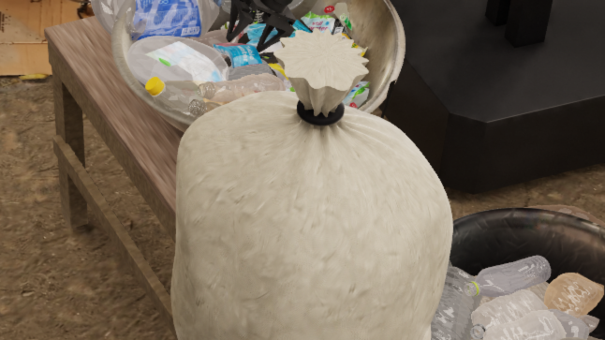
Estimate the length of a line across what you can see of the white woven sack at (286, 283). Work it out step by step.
Real span ~ 43.9 cm
Endpoints: (171, 278), (442, 290)
Span in the image = sqrt((442 - 171)**2 + (290 - 278)**2) = 271 px
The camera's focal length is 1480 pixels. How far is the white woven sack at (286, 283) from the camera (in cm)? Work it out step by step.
Depth = focal length * real span / span in the image = 1480 * 43.9 / 271 = 239.7 cm
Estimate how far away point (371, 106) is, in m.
2.69
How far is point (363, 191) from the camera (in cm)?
227.2
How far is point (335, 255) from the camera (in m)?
2.23
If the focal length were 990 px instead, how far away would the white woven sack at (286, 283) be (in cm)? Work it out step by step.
Depth = focal length * real span / span in the image = 990 * 43.9 / 271 = 160.4 cm
